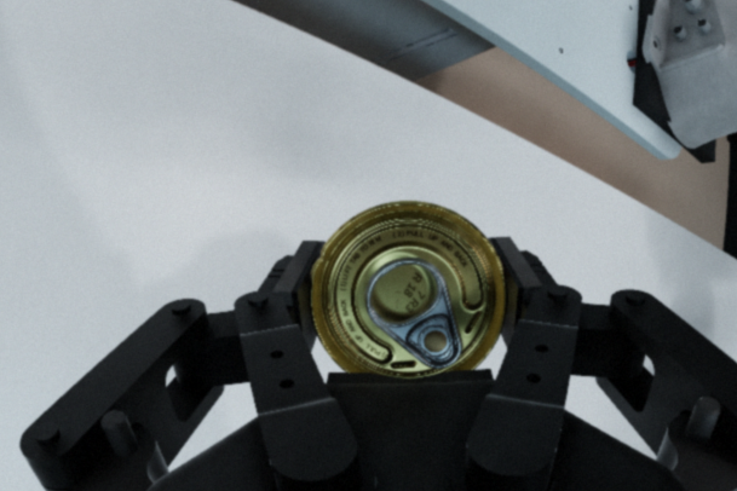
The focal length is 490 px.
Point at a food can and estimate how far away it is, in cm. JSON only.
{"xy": [452, 298], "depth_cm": 13.0}
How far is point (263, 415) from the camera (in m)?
0.06
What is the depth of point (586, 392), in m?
0.40
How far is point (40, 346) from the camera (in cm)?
18.9
